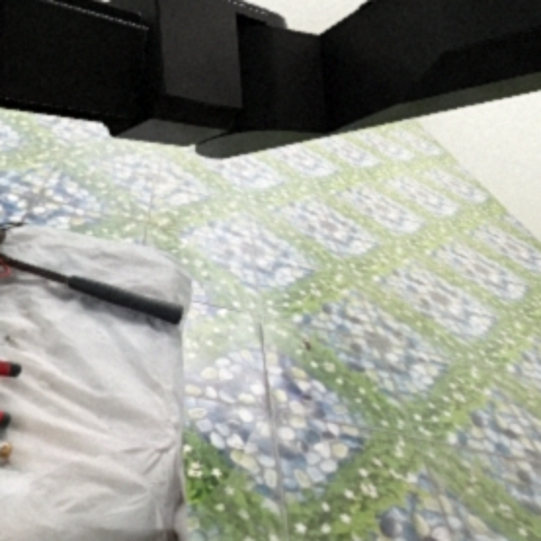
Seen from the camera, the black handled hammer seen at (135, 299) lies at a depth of sixty-four centimetres.
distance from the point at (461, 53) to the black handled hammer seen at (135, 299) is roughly forty-two centimetres
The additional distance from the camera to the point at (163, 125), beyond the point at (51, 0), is eight centimetres.
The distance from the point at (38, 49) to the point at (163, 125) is eleven centimetres.
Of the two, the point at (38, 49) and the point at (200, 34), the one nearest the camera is the point at (38, 49).
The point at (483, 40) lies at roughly thirty-eight centimetres from the camera.
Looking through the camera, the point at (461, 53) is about thirty-nine centimetres away.
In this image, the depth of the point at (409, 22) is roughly forty-one centimetres.
